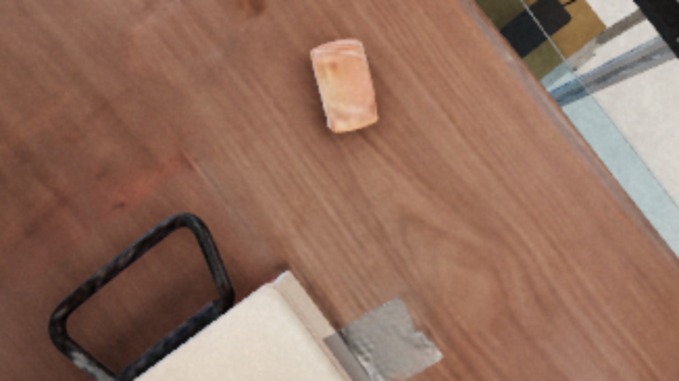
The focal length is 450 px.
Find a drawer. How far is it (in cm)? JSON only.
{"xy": [186, 221], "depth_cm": 23.0}
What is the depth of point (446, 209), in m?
0.270
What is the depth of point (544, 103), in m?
0.269
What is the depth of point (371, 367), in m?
0.270
